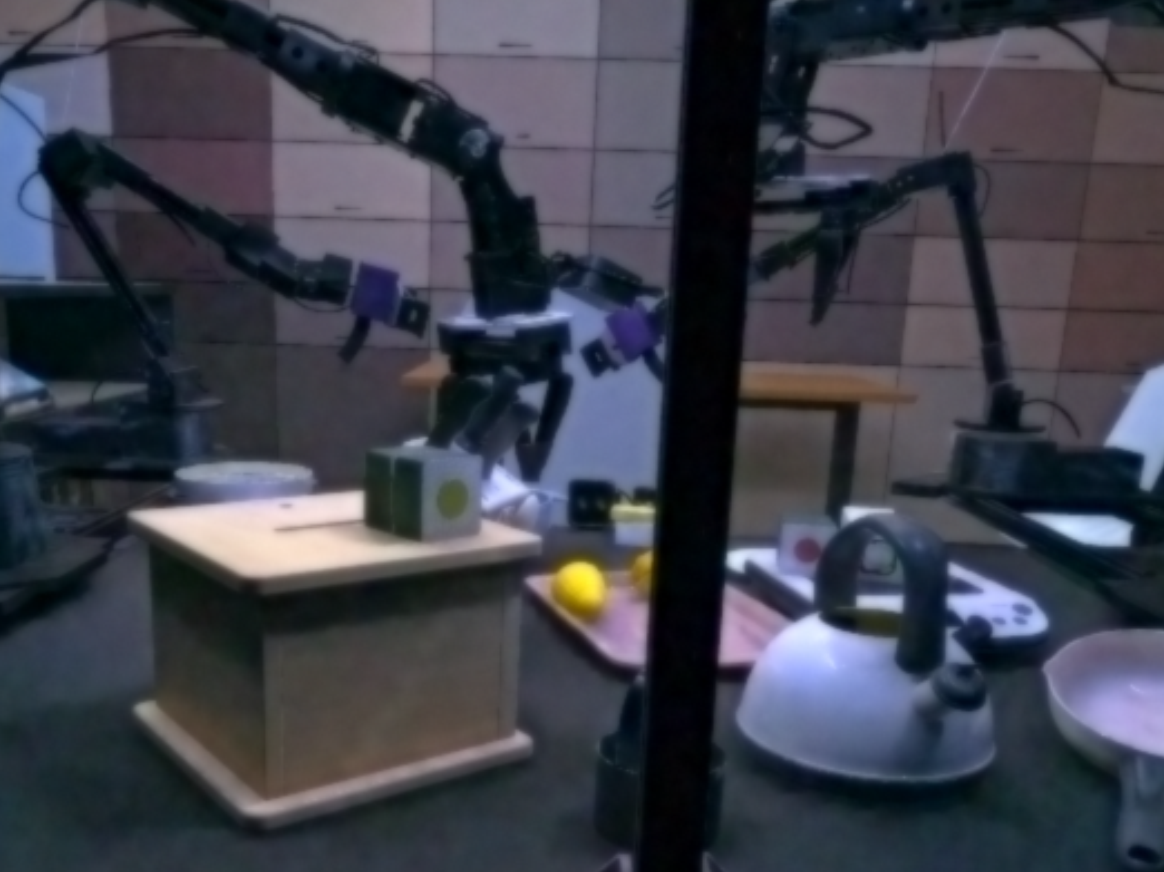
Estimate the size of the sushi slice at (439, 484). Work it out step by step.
Physical span ≈ 4.0 cm
Endpoints: (439, 453), (439, 541)
Span in the image = 541 - 453 = 88 px
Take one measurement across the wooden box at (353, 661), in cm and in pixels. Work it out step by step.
Physical span ≈ 18.1 cm
Endpoints: (154, 666), (519, 657)
Span in the image = √((519 - 154)² + (666 - 657)²) = 365 px
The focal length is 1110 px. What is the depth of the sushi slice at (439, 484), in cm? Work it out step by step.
Depth = focal length × physical span / span in the image = 1110 × 4.0 / 88 = 50.5 cm
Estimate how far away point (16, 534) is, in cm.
76.7
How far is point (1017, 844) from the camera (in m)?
0.48
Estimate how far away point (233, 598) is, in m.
0.47
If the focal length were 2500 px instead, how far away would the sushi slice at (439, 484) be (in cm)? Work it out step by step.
Depth = focal length × physical span / span in the image = 2500 × 4.0 / 88 = 113.6 cm
